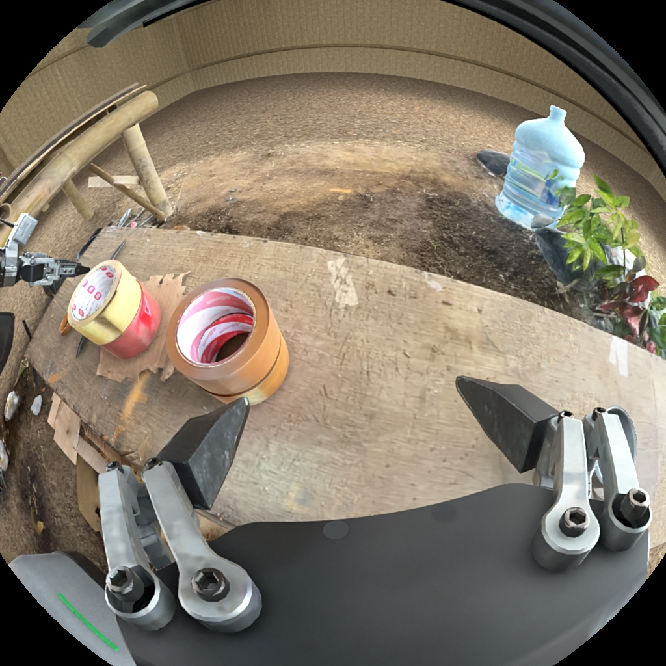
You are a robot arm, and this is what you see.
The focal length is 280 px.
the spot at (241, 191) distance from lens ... 884 millimetres.
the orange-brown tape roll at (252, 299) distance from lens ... 236 millimetres.
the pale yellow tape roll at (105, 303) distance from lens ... 230 millimetres.
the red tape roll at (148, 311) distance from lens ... 299 millimetres.
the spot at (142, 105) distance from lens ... 533 millimetres.
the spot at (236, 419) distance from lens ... 105 millimetres.
